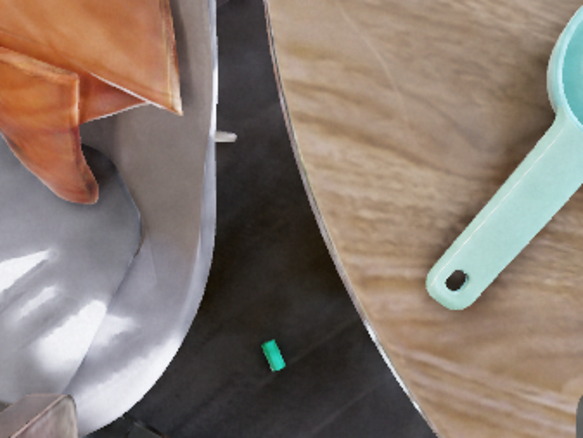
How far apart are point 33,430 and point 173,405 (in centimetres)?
124.7

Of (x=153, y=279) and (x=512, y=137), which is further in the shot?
(x=153, y=279)

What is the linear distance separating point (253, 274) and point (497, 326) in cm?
103.6

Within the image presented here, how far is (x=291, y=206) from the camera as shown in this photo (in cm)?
127.7

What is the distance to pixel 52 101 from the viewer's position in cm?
70.0

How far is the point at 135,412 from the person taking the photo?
1.25 m

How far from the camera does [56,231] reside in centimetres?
91.4

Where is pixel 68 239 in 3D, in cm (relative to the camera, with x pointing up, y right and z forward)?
(-3.3, -33.2, 91.2)

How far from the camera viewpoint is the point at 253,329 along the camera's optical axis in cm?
125.9

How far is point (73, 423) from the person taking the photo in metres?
0.09

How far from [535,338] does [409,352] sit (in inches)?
2.12

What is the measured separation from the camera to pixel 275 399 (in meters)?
1.25

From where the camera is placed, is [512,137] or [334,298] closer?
[512,137]

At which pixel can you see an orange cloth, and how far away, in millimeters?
(56, 21), 652 millimeters

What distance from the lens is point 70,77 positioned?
2.262 feet

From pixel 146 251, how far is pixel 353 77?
71.3 centimetres

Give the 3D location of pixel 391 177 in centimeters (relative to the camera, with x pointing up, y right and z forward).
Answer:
(1.7, 4.2, 25.0)
